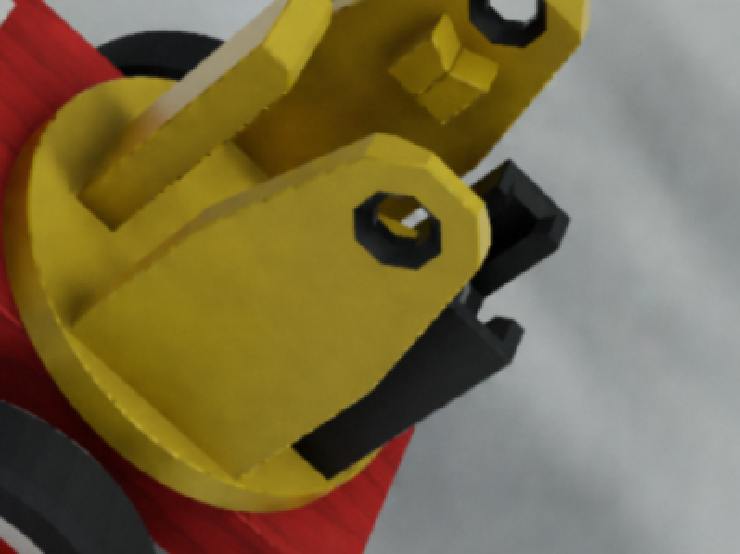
Operator: Distance of point (x=195, y=278) from the lens?
A. 28 cm
B. 16 cm
Robot: A
Operator: how far away is the turntable at (x=301, y=291) from the camera in this shot
A. 41 cm
B. 28 cm
Robot: B
Operator: Find the depth of point (x=420, y=273).
A. 13 cm
B. 27 cm
Robot: B
Operator: Give me the range from the camera to point (x=368, y=147).
A. 27 cm
B. 71 cm
C. 44 cm
Robot: A
Operator: How long would a straight line from point (x=203, y=30) to the turntable at (x=301, y=291) be?
A. 15 cm
B. 26 cm
Robot: A
Operator: Along the viewing direction, how far away is point (x=737, y=497)?
A. 133 cm
B. 46 cm
C. 78 cm
Robot: B
